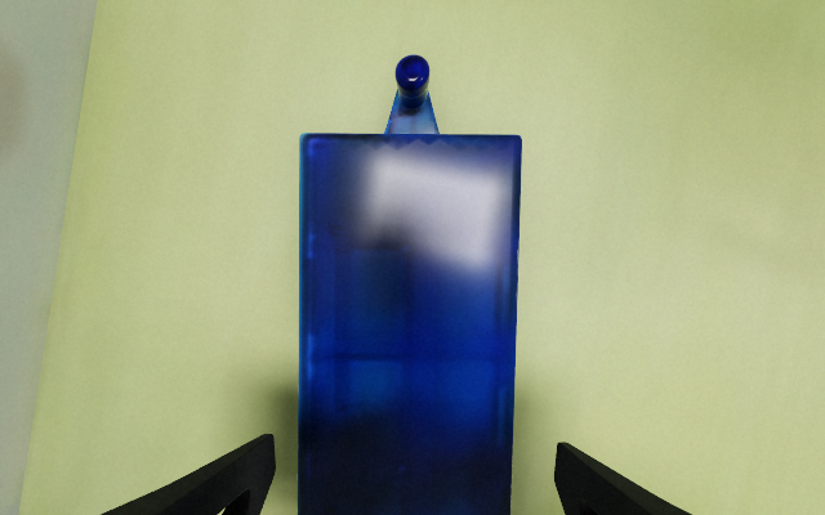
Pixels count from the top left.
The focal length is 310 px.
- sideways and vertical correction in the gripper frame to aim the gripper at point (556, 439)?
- Right by 2.7in / down by 1.3in.
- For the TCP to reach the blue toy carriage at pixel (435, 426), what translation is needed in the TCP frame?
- Right by 0.3in / up by 0.2in / forward by 0.3in.
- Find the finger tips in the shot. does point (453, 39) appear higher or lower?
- Higher.
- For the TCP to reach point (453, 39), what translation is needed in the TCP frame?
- Right by 0.7in / up by 6.1in / forward by 2.8in.
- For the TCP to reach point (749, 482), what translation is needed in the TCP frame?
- Right by 6.3in / down by 2.1in / forward by 1.8in.
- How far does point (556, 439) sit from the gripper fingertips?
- 3.5in.
